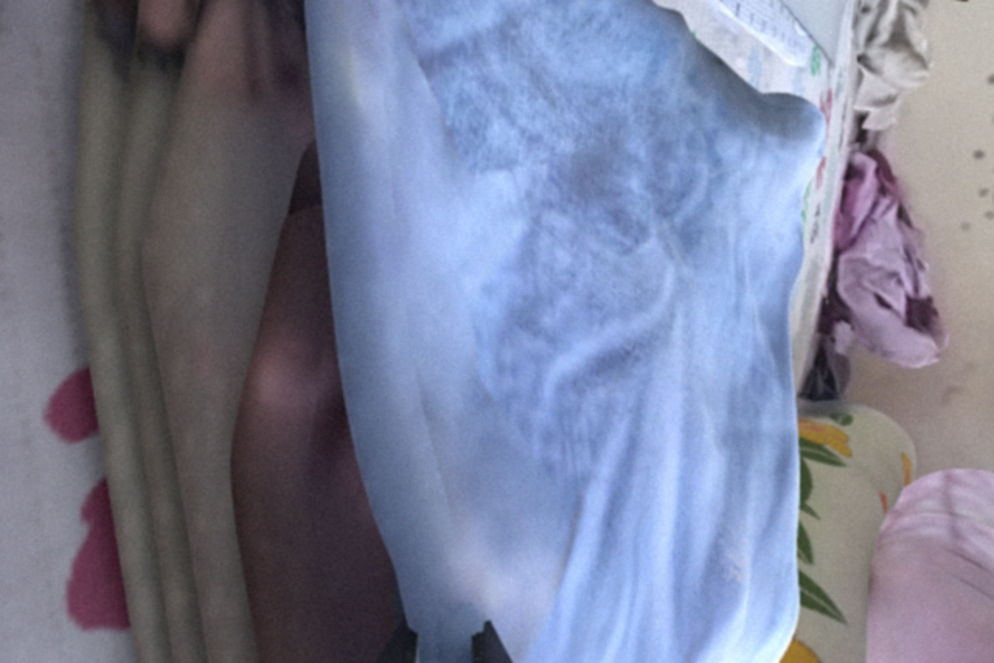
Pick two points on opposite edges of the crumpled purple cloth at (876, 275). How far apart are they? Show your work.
Physical span ~ 45.9 cm
Opposite edges: (852, 144), (893, 361)
Span in pixels = sqrt((893 - 852)**2 + (361 - 144)**2) = 221 px
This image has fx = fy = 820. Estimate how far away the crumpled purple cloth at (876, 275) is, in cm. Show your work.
Distance = focal length * physical span / span in pixels = 820 * 45.9 / 221 = 170.3 cm
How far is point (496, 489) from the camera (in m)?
0.162
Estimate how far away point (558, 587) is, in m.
0.176
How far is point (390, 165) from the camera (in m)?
0.151
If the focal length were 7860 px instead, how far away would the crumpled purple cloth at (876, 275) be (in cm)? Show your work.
Distance = focal length * physical span / span in pixels = 7860 * 45.9 / 221 = 1632.5 cm
